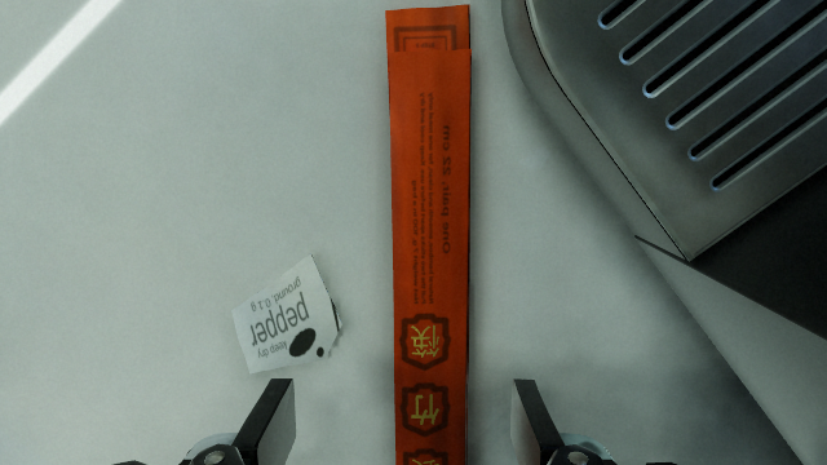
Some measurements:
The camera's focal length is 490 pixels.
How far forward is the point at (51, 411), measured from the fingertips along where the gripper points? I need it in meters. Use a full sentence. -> Depth-wise, along the approach, the point at (51, 411) lies in front of the fingers by 0.024 m.
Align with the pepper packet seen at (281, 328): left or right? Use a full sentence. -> To center on the pepper packet seen at (281, 328), the arm must translate left.
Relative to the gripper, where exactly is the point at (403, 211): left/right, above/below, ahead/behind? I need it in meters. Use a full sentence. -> Reaching the point at (403, 211) means the fingers travel 0.001 m to the right, 0.062 m up and 0.012 m forward.
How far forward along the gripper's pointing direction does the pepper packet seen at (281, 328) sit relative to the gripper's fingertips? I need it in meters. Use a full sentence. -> The gripper's remaining advance to be level with the pepper packet seen at (281, 328) is 0.019 m.
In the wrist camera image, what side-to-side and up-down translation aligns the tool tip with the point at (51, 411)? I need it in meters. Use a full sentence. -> The planar move that aligns the end effector with the point at (51, 411) is 0.142 m to the left and 0.022 m down.
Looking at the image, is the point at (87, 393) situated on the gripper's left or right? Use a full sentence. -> The lateral correction needed for the point at (87, 393) is to the left.
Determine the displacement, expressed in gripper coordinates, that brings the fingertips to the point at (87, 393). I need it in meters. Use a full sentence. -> The fingertips will meet the point at (87, 393) after a gripper-frame move of 0.126 m to the left, 0.013 m down and 0.024 m forward.
